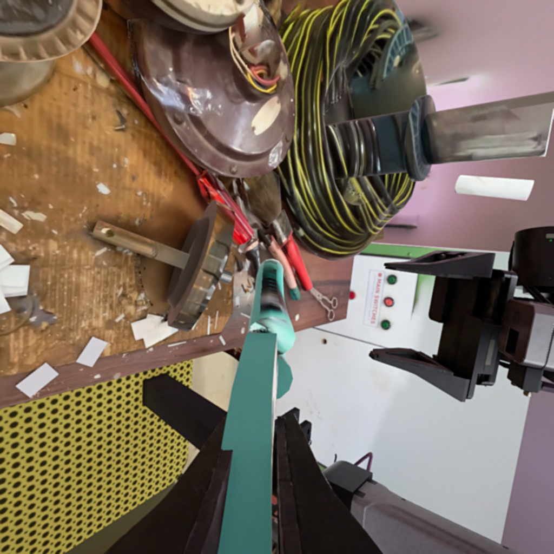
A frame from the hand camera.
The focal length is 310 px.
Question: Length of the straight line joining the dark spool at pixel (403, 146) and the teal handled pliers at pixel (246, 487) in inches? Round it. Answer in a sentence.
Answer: Between the dark spool at pixel (403, 146) and the teal handled pliers at pixel (246, 487), the distance is 17 inches.

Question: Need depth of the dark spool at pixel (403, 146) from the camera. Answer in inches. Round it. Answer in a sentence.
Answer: The dark spool at pixel (403, 146) sits 16 inches from the camera.

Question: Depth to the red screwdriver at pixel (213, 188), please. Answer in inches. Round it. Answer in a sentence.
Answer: By my estimate, the red screwdriver at pixel (213, 188) is 14 inches from the camera.

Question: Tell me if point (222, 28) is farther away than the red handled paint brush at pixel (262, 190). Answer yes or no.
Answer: no

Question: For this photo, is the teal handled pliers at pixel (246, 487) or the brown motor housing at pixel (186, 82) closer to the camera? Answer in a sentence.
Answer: The nearer to the camera, of the teal handled pliers at pixel (246, 487) and the brown motor housing at pixel (186, 82), is the teal handled pliers.

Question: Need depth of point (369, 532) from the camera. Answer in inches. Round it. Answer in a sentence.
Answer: The distance between the camera and point (369, 532) comes out to 14 inches.

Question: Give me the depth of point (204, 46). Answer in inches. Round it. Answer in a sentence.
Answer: The z-distance from the camera to point (204, 46) is 11 inches.

